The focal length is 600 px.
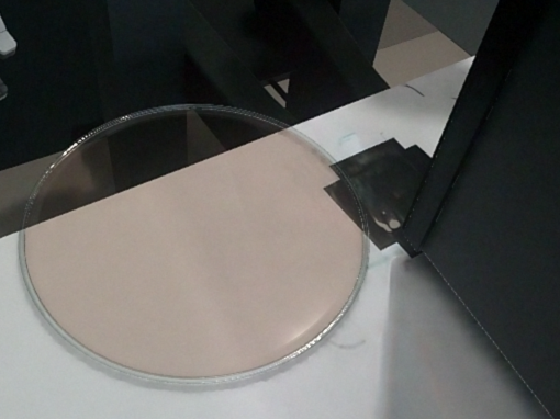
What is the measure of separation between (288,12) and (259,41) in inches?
4.79

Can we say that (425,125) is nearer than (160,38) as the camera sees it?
Yes

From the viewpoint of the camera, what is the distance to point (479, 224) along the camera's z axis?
0.514 m

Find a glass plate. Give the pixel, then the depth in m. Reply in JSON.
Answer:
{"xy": [156, 262], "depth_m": 0.592}

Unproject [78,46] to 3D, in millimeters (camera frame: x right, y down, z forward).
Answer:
(-696, -564, 2013)

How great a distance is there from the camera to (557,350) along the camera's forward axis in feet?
1.564

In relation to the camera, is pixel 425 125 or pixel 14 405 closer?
pixel 14 405

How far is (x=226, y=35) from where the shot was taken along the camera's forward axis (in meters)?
1.376

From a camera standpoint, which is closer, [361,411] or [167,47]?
[361,411]

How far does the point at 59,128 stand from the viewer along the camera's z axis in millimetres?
1752

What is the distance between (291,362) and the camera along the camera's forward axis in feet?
1.788

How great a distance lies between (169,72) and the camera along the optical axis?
114.2cm

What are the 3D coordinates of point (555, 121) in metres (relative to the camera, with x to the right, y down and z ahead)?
(0.182, -0.059, 0.415)

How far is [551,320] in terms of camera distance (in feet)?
1.550

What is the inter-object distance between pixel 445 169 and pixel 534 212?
0.296 ft

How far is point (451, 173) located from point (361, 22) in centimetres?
90.9

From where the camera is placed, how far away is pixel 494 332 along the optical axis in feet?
1.766

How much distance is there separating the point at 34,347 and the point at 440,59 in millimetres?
1931
